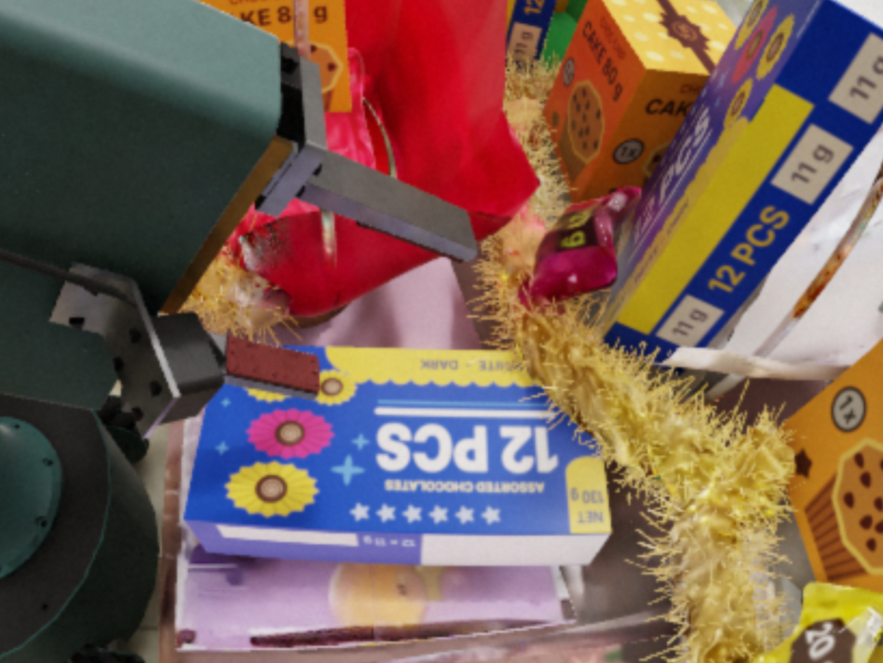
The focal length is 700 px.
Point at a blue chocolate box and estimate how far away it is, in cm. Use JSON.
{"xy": [391, 482], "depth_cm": 29.6}
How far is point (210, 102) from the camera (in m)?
0.14
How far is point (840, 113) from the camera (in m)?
0.20
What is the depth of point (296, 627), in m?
0.29
